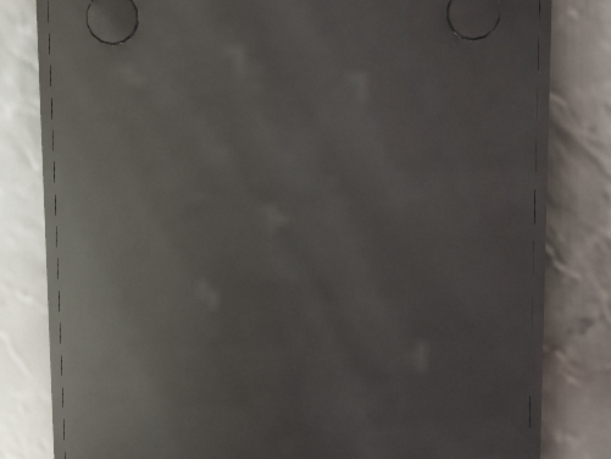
depth of the surface at (175,443) = 4.4 in
the surface at (379,191) z-depth = 4.3 in
the surface at (190,325) depth from viewpoint = 4.4 in
the surface at (175,443) / the surface at (46,32) distance = 2.3 in
the surface at (190,325) to the surface at (129,287) dist = 0.4 in
